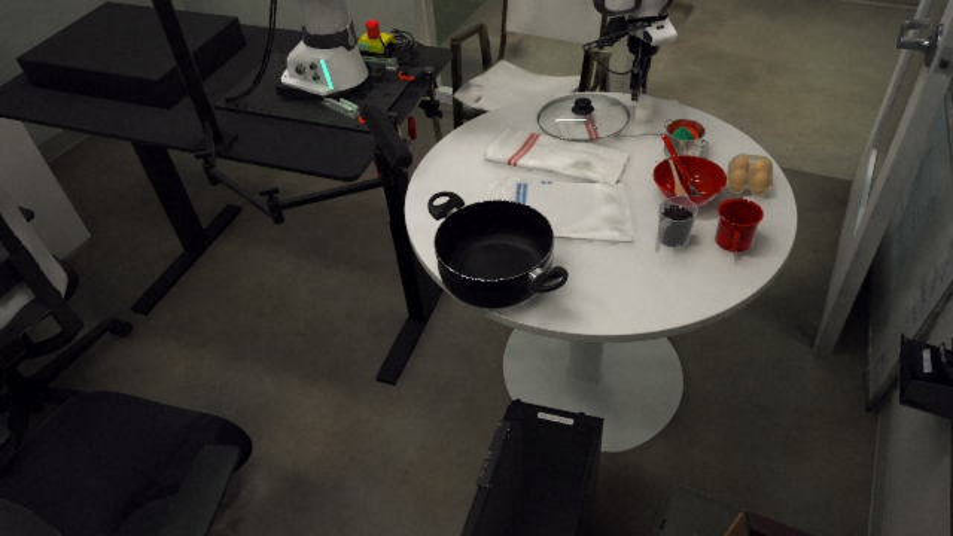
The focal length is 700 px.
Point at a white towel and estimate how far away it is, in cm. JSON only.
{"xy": [536, 148], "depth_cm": 180.2}
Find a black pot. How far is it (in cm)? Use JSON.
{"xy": [493, 235], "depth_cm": 155.4}
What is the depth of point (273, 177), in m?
3.007
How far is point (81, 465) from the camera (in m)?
1.519
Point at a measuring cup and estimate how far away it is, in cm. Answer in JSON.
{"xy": [672, 235], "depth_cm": 147.6}
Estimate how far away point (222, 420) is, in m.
1.577
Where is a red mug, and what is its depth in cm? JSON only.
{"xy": [737, 228], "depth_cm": 143.7}
